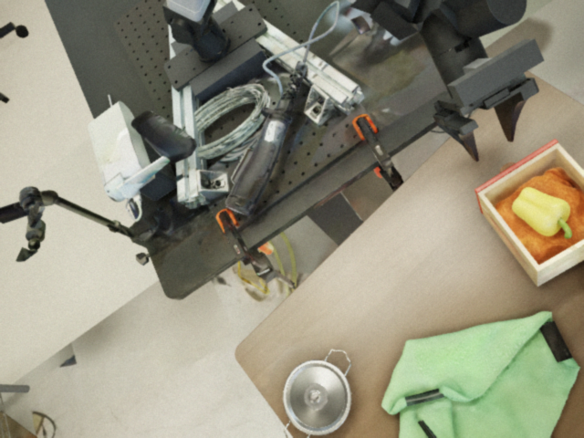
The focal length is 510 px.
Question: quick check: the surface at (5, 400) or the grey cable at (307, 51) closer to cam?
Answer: The grey cable at (307, 51).

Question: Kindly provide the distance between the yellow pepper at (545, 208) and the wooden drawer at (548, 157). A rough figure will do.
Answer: 3 in.

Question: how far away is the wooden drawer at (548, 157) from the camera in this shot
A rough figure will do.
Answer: 25 in.

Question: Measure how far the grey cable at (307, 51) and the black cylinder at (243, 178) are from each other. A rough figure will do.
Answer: 9 in.

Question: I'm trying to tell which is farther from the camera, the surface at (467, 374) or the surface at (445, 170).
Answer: The surface at (445, 170).

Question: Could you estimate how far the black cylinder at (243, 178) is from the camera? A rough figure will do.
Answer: 32 in.

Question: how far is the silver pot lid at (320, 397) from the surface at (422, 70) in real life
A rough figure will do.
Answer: 21 in.

